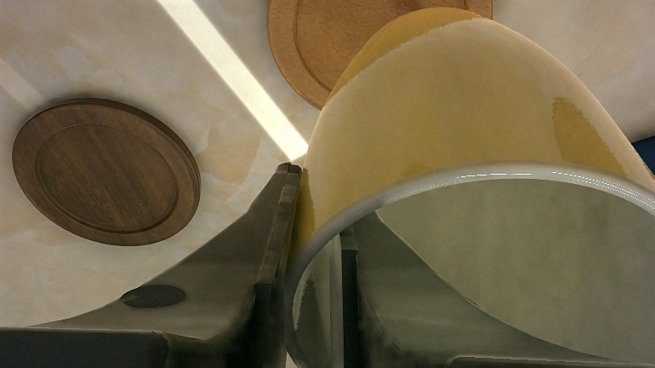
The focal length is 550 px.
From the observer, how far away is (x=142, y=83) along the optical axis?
0.252 metres

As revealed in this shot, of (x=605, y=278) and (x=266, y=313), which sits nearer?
(x=266, y=313)

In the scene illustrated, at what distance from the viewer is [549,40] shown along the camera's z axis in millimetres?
237

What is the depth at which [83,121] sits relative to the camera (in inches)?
10.07

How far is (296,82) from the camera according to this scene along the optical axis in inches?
9.53

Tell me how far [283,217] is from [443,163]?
0.108 feet

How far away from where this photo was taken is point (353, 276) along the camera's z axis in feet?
0.298

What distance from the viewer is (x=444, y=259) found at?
17.2cm

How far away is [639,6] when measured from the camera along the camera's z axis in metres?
0.228

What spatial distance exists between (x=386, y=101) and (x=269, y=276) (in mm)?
48

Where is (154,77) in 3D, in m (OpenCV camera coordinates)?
(-0.078, -0.048, 0.250)

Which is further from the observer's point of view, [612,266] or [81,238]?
[81,238]

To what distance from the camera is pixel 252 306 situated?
7.4 cm

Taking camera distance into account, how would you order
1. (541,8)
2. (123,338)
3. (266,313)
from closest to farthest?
(123,338), (266,313), (541,8)

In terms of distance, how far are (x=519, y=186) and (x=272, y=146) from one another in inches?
5.24

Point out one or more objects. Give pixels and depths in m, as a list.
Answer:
- dark brown coaster (130, 161): 0.272 m

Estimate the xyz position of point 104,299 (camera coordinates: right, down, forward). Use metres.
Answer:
(-0.139, 0.072, 0.347)

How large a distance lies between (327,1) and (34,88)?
0.461 feet
